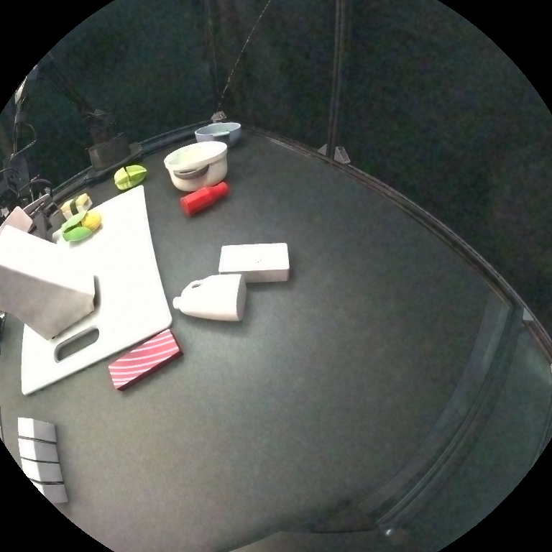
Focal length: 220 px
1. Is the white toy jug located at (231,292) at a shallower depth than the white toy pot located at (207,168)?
yes
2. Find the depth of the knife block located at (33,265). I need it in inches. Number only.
4.8
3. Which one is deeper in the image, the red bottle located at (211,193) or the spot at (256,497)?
red bottle located at (211,193)
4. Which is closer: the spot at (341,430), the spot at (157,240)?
spot at (341,430)
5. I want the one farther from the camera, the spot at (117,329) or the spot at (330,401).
spot at (117,329)
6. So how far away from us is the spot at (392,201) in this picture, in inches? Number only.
12.7
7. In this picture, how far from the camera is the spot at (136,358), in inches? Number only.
6.4
